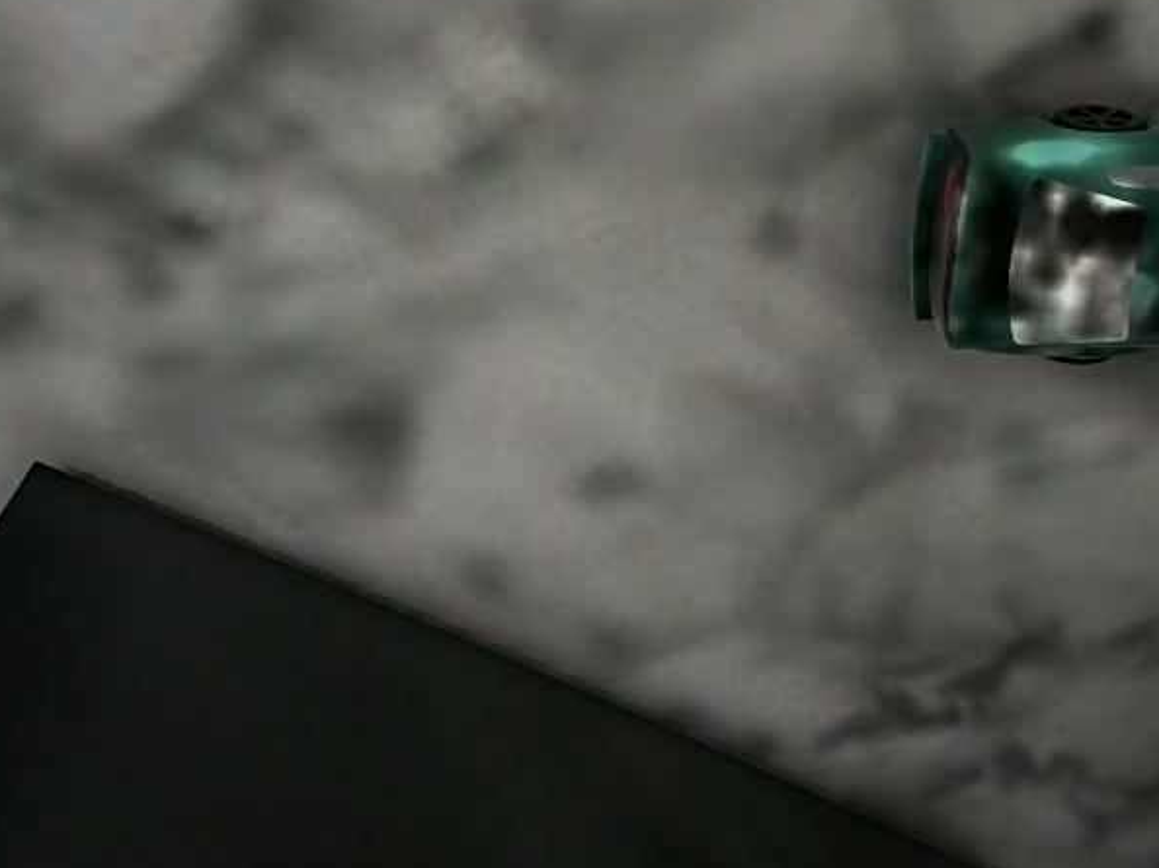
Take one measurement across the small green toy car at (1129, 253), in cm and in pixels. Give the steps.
Physical size ~ 2.6 cm
Opposite edges: (1129, 109), (1129, 354)
Size in pixels = 354 - 109 = 245 px
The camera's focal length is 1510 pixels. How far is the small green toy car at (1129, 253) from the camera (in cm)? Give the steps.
Distance from the camera = focal length * physical size / size in pixels = 1510 * 2.6 / 245 = 16.0 cm
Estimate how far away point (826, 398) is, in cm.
18.1
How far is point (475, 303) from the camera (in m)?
0.174
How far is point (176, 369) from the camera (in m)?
0.177
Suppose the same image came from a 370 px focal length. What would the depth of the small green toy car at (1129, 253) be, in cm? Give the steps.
Distance from the camera = focal length * physical size / size in pixels = 370 * 2.6 / 245 = 3.9 cm
